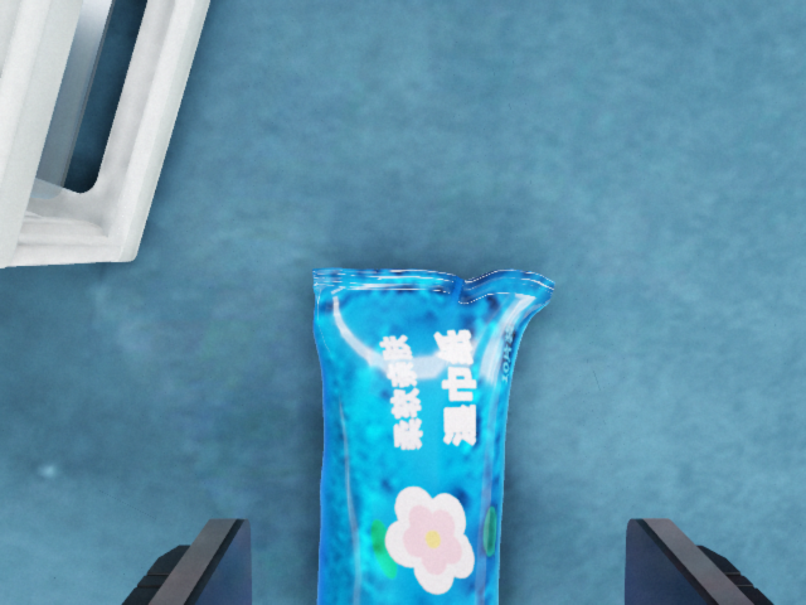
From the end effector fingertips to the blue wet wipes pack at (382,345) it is 58 millimeters.
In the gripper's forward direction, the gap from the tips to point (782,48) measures 72 millimeters.
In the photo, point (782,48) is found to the right of the gripper.
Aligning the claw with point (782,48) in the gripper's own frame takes 102 millimeters to the right and 118 millimeters up.
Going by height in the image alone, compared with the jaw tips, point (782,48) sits higher.
